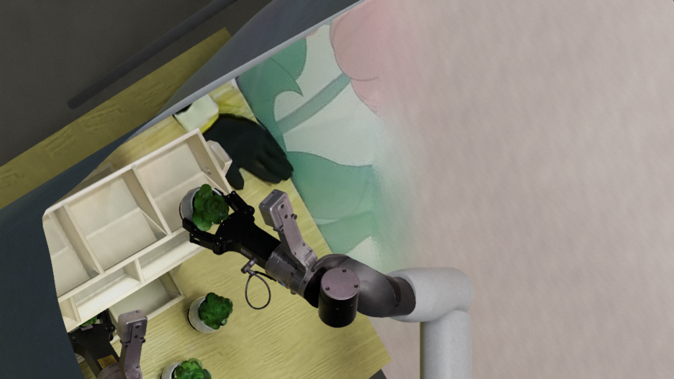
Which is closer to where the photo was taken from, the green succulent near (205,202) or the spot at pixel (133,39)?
The green succulent near (205,202).
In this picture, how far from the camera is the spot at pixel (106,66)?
Roughly 414 cm.
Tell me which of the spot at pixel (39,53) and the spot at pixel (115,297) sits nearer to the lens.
The spot at pixel (115,297).
